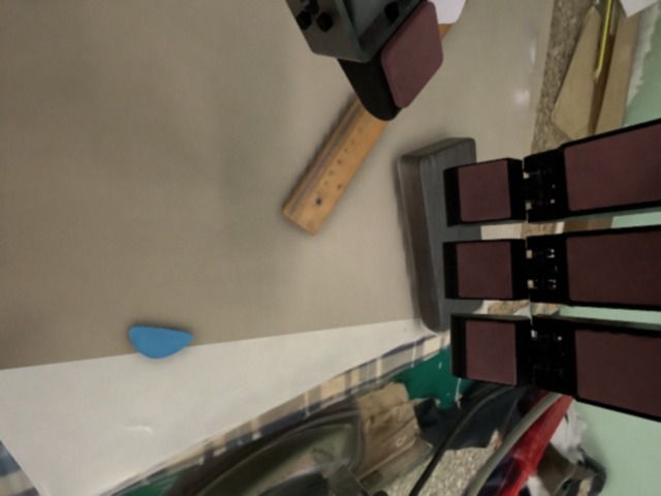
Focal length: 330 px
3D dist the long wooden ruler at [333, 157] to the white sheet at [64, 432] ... 0.264 m
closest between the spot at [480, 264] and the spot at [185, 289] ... the spot at [480, 264]
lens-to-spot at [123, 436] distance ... 0.239 m
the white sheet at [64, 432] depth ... 0.219 m
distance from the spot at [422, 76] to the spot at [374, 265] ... 0.228 m
